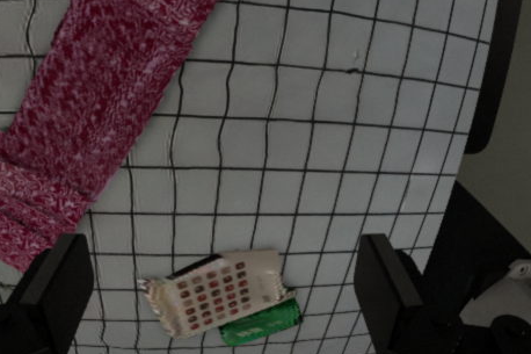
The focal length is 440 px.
> Guess the length of the flat rectangular packet at (x=179, y=305).
A) 142 millimeters
B) 382 millimeters
C) 233 millimeters
D) 628 millimeters
A) 142 millimeters
> Estimate how far from the lens the pink patterned rectangle at (x=4, y=202) is.
A) 559 millimeters
B) 357 millimeters
B) 357 millimeters
